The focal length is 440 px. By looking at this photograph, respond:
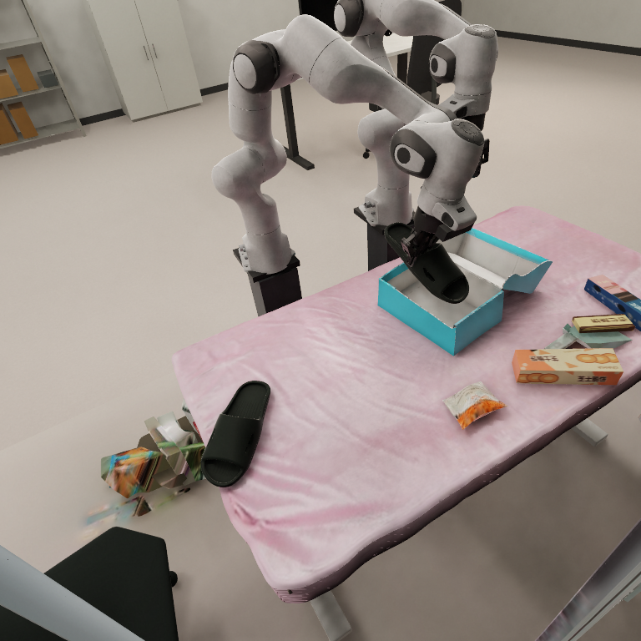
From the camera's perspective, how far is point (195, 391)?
44.10 inches

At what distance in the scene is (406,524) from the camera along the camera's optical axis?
83.7cm

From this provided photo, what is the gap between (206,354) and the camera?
1.215 metres

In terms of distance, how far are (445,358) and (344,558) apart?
54.2 centimetres

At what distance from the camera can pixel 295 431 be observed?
1003 mm

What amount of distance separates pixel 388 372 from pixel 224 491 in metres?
0.473

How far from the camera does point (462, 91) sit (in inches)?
41.87

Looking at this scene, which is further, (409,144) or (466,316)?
(466,316)

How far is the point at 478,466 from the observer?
902mm

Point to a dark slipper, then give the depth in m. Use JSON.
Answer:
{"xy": [455, 289], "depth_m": 1.089}

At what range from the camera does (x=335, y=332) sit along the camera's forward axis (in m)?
1.232

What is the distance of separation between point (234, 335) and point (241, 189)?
0.409 m

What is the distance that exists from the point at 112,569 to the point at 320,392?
670 mm

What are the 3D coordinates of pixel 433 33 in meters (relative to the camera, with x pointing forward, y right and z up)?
(1.204, 0.309, 0.784)

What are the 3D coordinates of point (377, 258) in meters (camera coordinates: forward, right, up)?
(1.723, 0.224, 0.243)

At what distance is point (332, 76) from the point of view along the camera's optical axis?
2.909ft

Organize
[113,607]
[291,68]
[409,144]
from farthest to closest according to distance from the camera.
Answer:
[113,607], [291,68], [409,144]

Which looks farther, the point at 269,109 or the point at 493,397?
the point at 269,109
